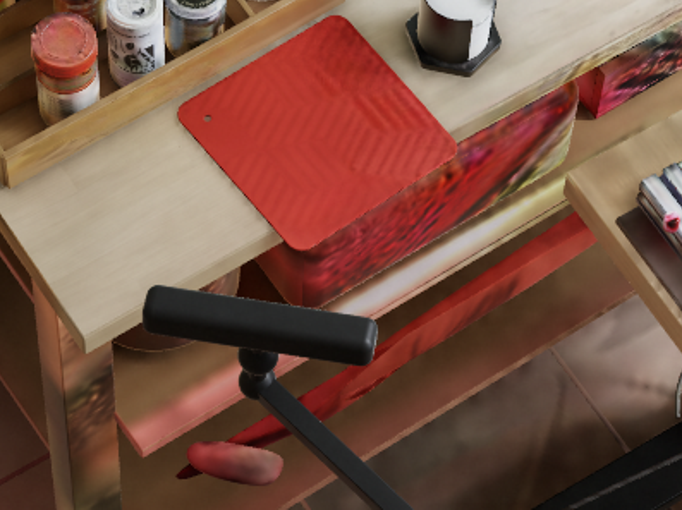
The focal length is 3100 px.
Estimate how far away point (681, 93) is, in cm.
329.3
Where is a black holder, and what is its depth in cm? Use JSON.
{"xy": [440, 48], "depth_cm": 278.8}
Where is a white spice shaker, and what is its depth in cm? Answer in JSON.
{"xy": [127, 21], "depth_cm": 267.1}
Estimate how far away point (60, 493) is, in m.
3.199
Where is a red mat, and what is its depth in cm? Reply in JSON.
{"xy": [334, 107], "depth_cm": 278.0}
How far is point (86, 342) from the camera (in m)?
2.654
